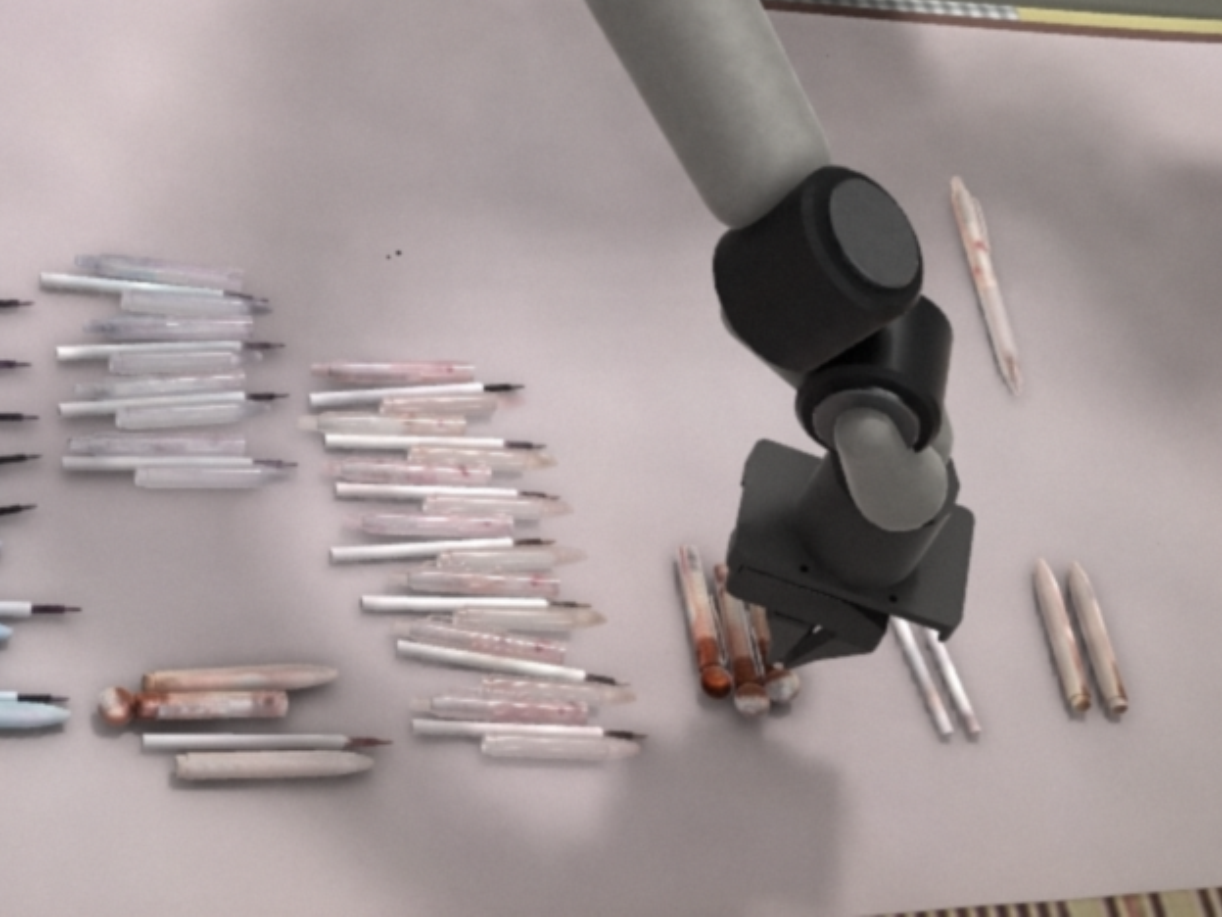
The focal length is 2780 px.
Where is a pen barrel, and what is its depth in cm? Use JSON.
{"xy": [1089, 627], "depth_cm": 135.5}
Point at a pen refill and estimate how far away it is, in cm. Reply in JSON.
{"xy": [130, 463], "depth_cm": 127.3}
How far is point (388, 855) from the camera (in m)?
1.19
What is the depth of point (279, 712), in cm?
121.2
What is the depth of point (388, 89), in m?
1.47
